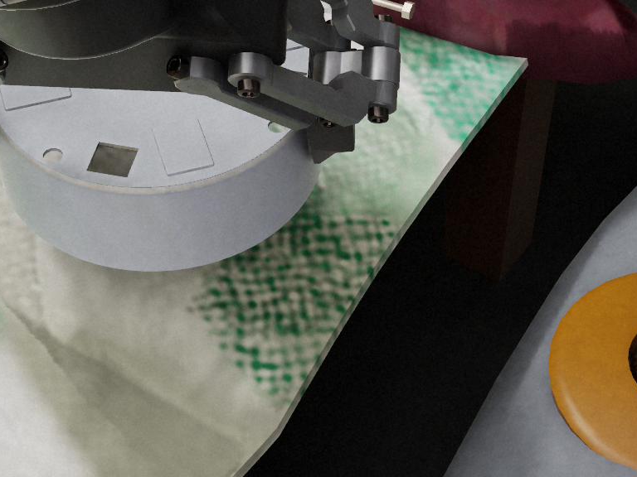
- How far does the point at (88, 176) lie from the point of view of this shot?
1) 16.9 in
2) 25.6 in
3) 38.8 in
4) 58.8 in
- 1)
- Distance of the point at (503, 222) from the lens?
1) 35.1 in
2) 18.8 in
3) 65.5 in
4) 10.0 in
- 1)
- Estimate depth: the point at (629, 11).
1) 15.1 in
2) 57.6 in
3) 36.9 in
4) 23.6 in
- 4)
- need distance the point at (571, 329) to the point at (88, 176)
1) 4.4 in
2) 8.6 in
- 2)
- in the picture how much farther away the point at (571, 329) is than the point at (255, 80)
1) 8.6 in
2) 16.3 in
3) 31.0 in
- 1)
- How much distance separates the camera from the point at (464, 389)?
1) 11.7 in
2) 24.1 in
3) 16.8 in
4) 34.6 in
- 4)
